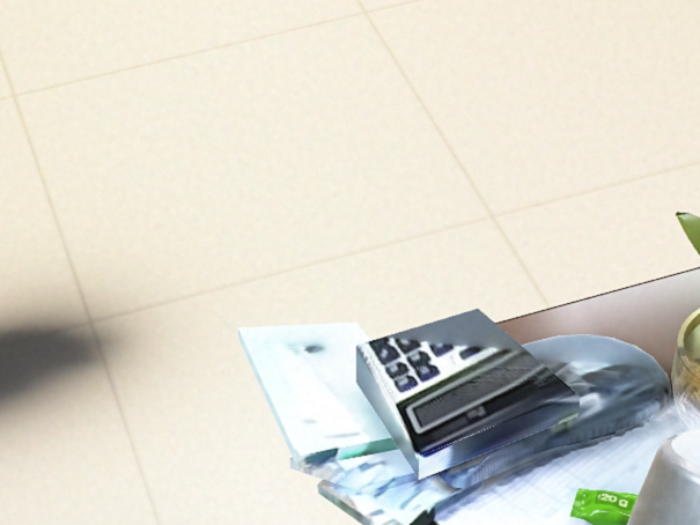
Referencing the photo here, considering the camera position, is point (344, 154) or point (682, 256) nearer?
point (682, 256)

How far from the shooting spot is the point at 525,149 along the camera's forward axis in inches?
118.69

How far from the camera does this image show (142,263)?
9.434 feet

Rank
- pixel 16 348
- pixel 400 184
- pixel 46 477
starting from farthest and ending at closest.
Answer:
pixel 400 184, pixel 16 348, pixel 46 477

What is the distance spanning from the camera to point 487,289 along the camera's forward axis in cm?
277.1

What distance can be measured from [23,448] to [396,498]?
4.157 feet

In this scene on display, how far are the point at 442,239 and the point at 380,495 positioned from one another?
1.454 meters

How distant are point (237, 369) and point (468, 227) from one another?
1.396 ft

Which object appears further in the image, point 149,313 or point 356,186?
point 356,186

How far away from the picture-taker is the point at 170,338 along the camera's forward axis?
274.5 cm

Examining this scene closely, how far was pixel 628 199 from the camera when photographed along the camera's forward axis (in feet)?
9.522

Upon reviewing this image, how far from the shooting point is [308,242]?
2883 millimetres

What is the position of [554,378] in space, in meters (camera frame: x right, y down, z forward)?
(0.148, 0.084, 1.439)

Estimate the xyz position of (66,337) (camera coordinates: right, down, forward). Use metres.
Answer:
(-0.393, 0.104, 2.763)

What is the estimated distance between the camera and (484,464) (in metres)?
1.418

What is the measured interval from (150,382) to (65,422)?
0.422 ft

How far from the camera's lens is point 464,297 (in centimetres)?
276.2

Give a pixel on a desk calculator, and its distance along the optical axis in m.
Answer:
(466, 367), 1.441 m
